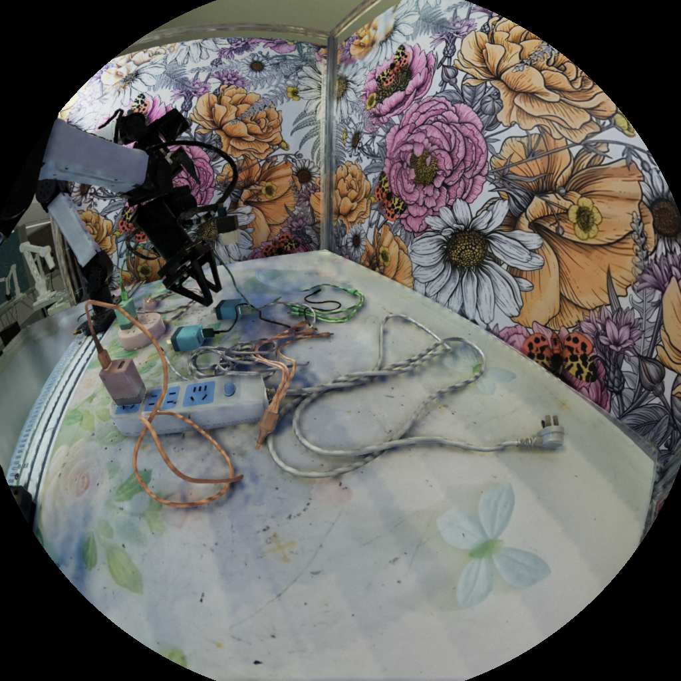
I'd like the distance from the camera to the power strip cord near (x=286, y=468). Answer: It's 18.7 cm away.
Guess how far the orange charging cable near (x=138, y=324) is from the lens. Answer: The depth is 15.0 cm.
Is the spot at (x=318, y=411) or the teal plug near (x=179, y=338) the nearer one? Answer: Should be the spot at (x=318, y=411).
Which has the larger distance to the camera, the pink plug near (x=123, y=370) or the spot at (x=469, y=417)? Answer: The spot at (x=469, y=417), by depth.
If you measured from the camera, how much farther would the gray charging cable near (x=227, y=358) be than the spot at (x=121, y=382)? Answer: by 9.5 cm
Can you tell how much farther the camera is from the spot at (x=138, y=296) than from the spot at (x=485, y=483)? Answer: Roughly 38.9 cm.
